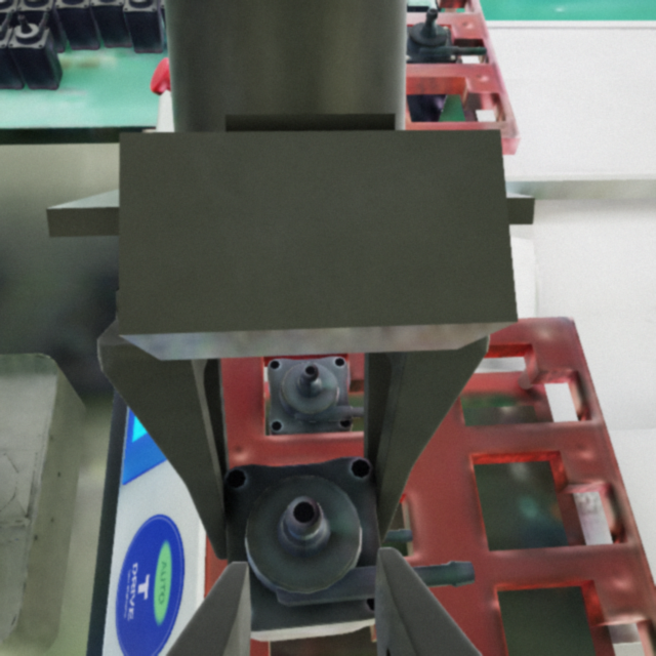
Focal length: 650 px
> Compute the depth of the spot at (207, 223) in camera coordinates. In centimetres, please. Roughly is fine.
7 cm
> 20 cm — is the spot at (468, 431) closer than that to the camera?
No
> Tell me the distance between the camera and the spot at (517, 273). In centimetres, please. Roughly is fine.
49 cm
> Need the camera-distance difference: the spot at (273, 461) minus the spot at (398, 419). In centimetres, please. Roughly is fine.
15 cm
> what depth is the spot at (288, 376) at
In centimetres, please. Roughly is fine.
33 cm
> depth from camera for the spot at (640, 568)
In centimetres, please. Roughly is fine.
30 cm
